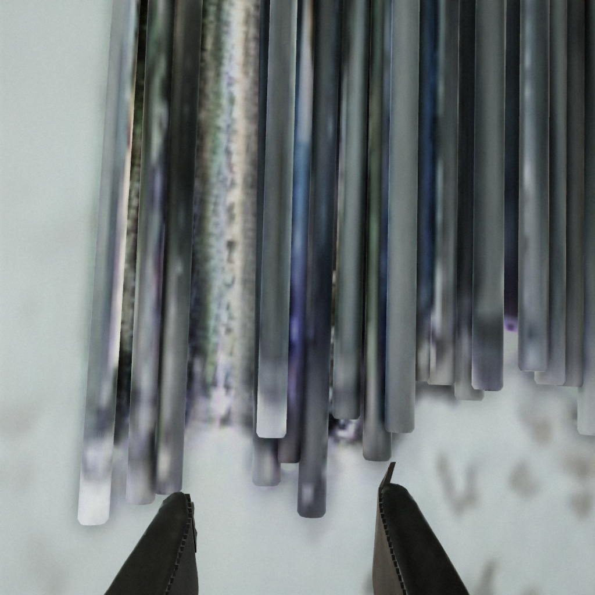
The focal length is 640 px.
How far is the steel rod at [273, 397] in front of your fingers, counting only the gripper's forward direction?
4.4 cm.
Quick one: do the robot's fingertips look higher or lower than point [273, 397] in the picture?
Lower.
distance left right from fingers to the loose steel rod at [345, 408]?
Right by 1.3 cm.
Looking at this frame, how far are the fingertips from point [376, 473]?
6.1 cm.
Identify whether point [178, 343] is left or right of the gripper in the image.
Left.
